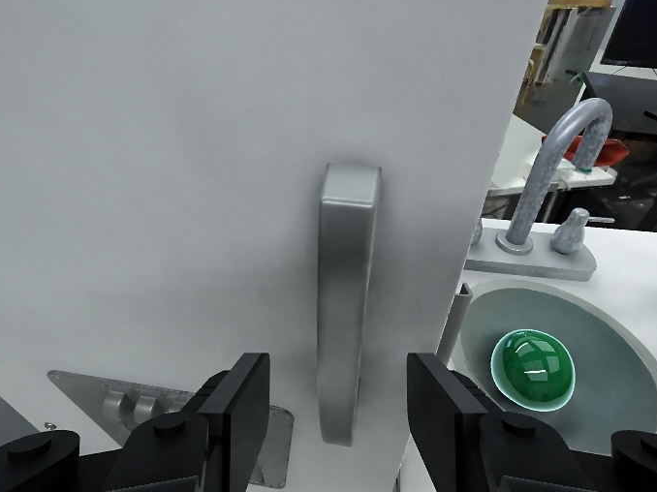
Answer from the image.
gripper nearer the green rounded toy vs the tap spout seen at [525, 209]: The green rounded toy
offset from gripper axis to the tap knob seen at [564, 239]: 23.3cm to the right, then 4.1cm up
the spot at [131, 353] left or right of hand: Left
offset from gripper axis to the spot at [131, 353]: 9.5cm to the left, then 1.1cm down
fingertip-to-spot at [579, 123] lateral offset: 21.0cm to the right
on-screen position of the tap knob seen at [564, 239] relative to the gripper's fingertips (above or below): Above
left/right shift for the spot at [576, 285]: 24.3cm to the right
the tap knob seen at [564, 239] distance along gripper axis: 24.9cm
